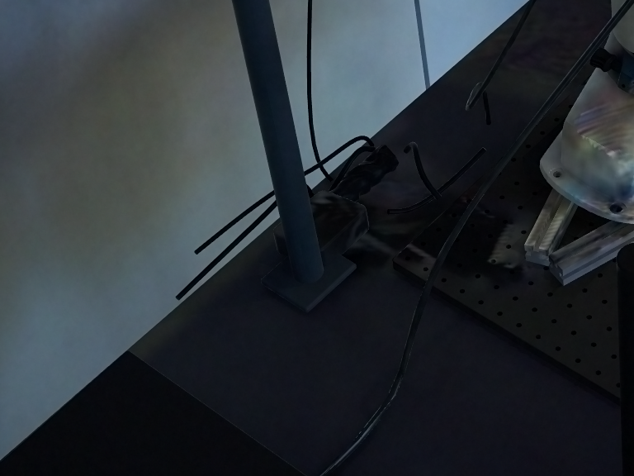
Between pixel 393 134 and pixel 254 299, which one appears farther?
pixel 393 134

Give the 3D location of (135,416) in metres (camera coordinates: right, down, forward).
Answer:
(-0.176, 0.173, 1.882)

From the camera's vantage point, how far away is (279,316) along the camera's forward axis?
205.7 cm

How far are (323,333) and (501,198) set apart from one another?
0.254 m

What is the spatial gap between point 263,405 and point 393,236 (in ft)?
0.835

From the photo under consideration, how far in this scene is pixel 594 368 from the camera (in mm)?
1938

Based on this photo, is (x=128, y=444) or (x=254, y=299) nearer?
(x=128, y=444)

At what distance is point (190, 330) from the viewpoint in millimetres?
2062

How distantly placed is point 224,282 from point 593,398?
42.7cm

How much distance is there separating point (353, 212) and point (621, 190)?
0.953 ft

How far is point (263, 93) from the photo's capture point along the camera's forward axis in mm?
1858

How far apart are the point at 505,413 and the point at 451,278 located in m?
0.177

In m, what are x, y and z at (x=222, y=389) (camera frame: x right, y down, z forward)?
(-0.098, 0.156, 2.003)

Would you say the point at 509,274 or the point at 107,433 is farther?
the point at 509,274

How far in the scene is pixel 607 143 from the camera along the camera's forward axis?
1.985 metres

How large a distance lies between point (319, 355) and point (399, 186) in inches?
9.70

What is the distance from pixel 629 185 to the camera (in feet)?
6.535

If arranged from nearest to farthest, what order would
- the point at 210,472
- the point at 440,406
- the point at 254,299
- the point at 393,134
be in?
the point at 210,472, the point at 440,406, the point at 254,299, the point at 393,134

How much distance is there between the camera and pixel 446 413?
1.943 meters

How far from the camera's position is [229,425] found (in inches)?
73.19

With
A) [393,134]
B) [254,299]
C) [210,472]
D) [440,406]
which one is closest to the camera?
[210,472]

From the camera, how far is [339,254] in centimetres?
209.0

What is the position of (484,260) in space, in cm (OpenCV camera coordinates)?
(17.7, 2.4, 205.2)
